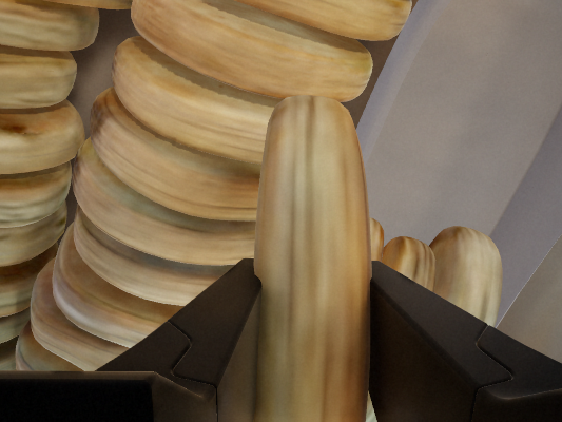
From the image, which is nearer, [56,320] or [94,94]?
[56,320]

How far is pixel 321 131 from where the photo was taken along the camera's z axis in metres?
0.109

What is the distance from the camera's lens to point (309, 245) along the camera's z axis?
0.095 m

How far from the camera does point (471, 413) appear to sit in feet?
0.208

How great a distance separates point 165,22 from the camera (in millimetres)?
193

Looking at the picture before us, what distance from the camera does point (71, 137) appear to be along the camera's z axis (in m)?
0.270

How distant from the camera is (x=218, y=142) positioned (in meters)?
0.200

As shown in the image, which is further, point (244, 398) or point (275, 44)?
point (275, 44)

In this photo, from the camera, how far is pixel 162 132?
20.4 cm

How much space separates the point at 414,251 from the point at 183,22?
0.447 ft

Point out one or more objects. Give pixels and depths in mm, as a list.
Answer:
- loose cookie [312, 136]: 107 mm

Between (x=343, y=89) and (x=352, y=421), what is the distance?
0.452ft

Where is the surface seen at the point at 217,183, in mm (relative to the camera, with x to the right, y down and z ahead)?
(-22, -10, 203)

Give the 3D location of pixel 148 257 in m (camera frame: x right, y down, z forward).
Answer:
(-0.052, 0.018, 0.225)

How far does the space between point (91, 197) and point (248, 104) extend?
0.070 meters

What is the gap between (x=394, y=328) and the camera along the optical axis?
0.086 m

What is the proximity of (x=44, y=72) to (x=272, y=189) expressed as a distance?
0.183 meters

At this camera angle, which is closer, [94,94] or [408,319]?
[408,319]
